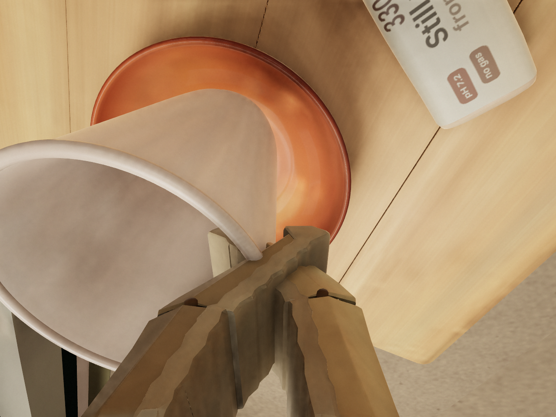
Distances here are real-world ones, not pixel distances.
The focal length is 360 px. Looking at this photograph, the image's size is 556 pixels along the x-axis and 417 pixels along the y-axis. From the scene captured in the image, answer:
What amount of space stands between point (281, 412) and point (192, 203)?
1.59m

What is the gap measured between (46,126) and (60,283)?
26.3 cm

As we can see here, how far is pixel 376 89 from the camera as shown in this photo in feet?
0.88

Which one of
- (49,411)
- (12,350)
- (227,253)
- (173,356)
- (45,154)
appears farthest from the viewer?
(49,411)

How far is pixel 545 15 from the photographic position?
224 mm

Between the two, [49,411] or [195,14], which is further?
[49,411]

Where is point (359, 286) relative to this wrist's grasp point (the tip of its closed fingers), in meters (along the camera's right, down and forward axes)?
(0.090, 0.073, 0.239)

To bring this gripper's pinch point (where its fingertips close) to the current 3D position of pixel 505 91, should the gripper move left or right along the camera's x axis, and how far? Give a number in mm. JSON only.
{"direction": "right", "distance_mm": 134}

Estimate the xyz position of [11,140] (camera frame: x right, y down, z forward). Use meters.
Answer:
(-0.270, -0.069, 0.363)

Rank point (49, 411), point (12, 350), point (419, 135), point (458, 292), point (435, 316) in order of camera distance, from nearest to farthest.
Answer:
point (419, 135) < point (458, 292) < point (435, 316) < point (12, 350) < point (49, 411)

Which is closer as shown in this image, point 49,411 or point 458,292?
point 458,292

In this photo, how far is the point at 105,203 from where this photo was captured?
168 mm

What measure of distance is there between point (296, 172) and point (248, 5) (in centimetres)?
13.0

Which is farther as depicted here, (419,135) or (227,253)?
(419,135)

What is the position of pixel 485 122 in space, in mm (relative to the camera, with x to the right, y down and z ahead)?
(154, -64, 265)

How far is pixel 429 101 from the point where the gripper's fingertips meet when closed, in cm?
14.5

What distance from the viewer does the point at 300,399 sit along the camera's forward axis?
0.235 feet

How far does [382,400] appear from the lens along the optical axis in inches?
2.72

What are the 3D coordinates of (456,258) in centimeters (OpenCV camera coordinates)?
(16.8, 4.7, 33.5)

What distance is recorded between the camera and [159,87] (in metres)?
0.28

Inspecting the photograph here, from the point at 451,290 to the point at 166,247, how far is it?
29.5cm

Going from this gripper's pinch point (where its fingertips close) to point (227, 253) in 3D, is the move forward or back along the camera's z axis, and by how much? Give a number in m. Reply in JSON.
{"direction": "back", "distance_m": 0.024}

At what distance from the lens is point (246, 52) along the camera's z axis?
0.716 ft

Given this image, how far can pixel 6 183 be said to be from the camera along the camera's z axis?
110mm

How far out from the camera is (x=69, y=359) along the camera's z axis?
1387 mm

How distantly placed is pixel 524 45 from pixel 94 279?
0.25 m

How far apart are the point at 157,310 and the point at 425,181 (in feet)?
0.77
